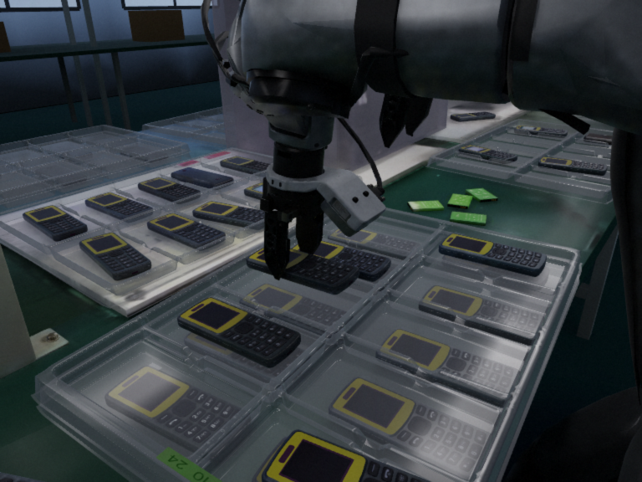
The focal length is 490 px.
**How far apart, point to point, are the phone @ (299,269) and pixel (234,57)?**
Approximately 25.1 cm.

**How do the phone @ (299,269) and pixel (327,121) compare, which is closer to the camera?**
Pixel (327,121).

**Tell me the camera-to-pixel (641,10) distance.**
Approximately 16.0 cm.

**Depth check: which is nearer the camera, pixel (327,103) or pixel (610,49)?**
Pixel (610,49).

